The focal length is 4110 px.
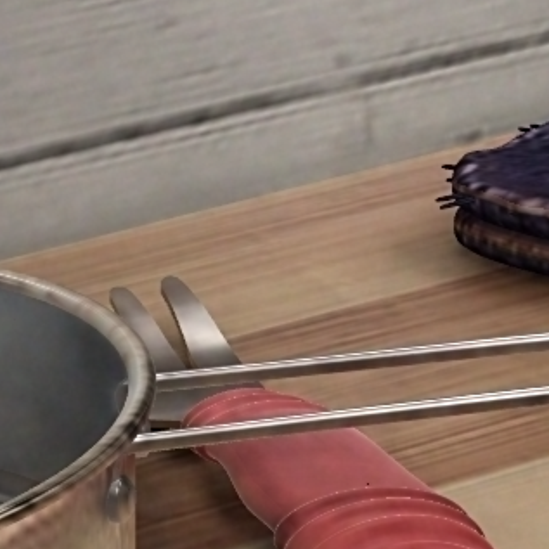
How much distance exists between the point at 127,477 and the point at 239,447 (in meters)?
0.029

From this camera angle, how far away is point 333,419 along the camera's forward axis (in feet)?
1.411

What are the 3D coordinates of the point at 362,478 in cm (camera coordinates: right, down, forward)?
(1.0, 2.2, 45.0)

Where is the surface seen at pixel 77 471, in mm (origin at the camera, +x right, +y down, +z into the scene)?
(-20, 20, 422)

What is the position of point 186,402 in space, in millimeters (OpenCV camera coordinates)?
(-11, 16, 510)

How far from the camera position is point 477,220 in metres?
0.553

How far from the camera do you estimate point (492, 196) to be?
21.59 inches

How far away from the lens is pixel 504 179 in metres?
0.552

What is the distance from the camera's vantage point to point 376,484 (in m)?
0.448

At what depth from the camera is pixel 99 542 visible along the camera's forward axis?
1.423 feet

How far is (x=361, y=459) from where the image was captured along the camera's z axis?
456mm

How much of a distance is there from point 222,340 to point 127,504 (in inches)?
3.74

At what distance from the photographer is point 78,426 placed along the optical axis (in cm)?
47.2

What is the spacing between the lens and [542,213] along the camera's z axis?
0.542 meters
